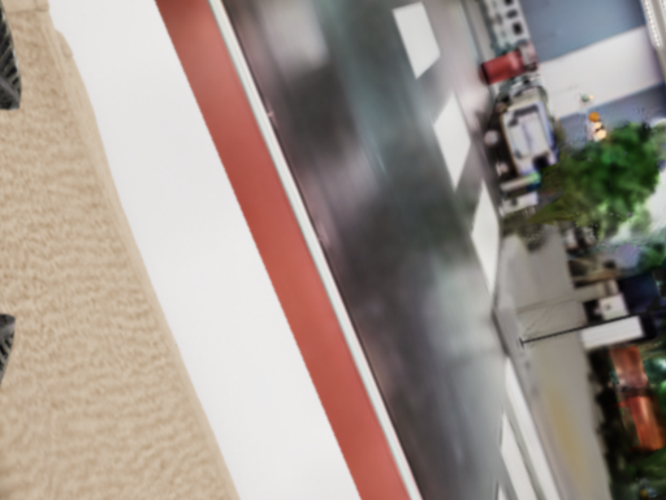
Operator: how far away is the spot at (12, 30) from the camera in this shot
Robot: 15.5 inches.
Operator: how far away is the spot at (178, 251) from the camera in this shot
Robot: 20.0 inches.
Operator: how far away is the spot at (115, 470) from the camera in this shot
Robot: 14.8 inches.
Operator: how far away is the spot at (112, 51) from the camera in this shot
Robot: 19.8 inches.
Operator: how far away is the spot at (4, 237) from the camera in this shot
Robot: 13.9 inches.
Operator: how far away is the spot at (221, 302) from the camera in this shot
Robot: 21.2 inches.
